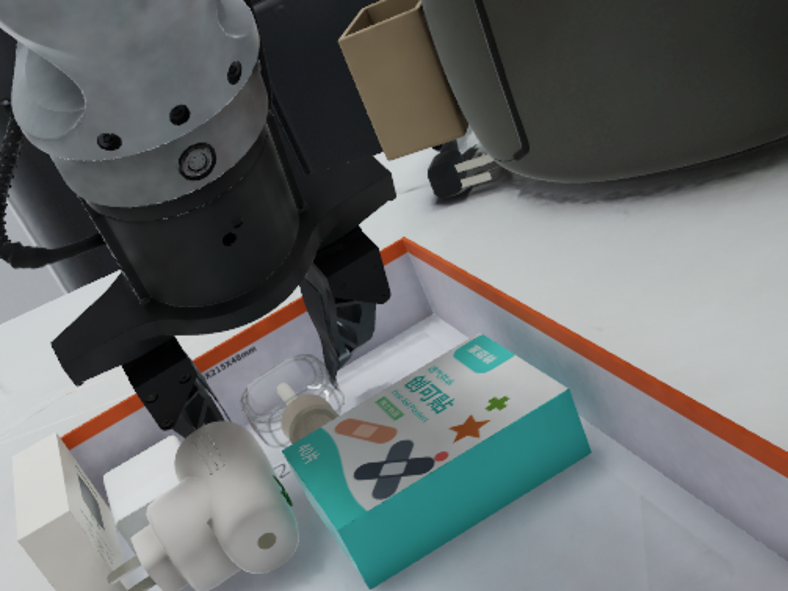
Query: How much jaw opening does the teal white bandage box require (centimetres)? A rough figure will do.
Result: 10
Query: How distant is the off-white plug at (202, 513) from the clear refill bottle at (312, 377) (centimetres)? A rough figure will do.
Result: 10
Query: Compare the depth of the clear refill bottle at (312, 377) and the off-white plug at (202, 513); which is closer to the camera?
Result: off-white plug
